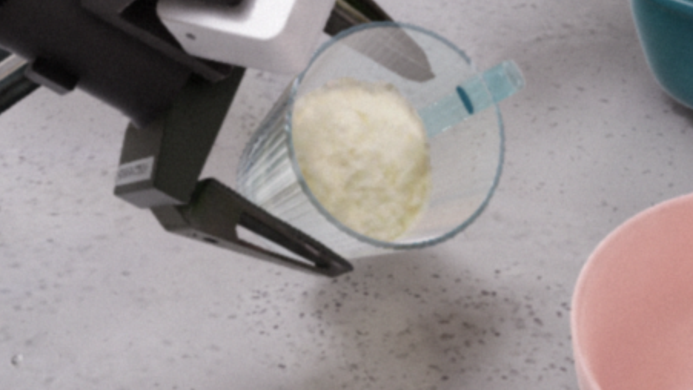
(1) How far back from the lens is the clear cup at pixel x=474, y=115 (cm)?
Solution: 39.6 cm
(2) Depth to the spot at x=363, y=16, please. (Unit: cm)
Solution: 40.9 cm
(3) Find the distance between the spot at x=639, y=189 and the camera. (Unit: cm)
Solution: 51.6 cm
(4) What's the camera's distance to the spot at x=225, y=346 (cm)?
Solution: 45.8 cm
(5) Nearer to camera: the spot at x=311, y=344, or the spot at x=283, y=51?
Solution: the spot at x=283, y=51
